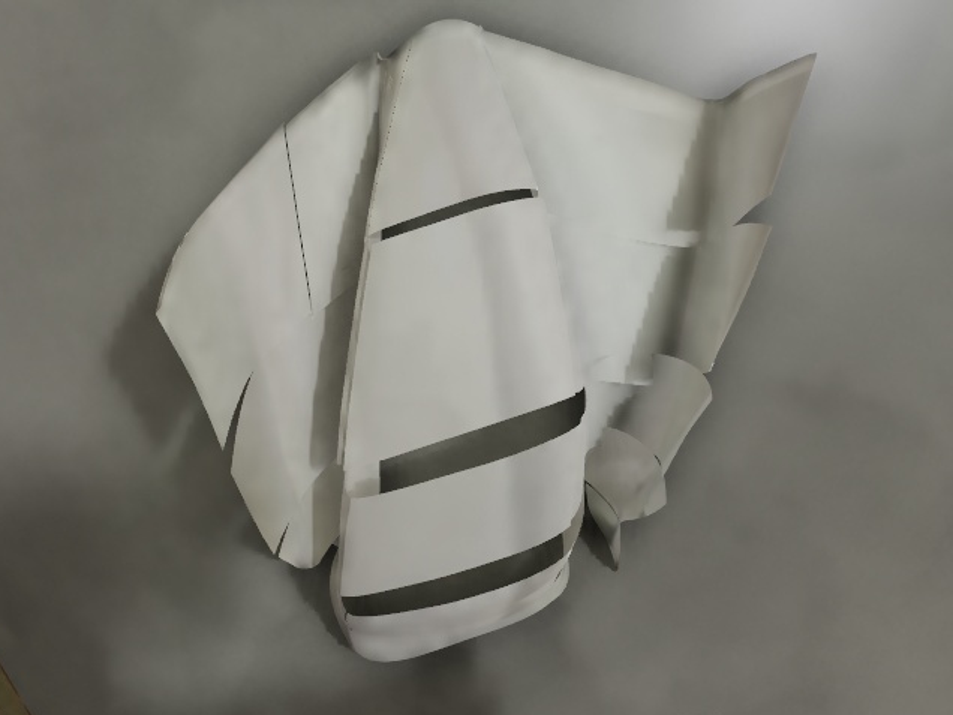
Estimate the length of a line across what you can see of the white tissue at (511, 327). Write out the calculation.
Physical size ≈ 11.5 cm
Opposite edges: (198, 217), (711, 398)
Apparent size = √((711 − 198)² + (398 − 217)²) = 544 px
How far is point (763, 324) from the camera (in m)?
0.223
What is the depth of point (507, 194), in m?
0.216
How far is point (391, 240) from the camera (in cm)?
17.5
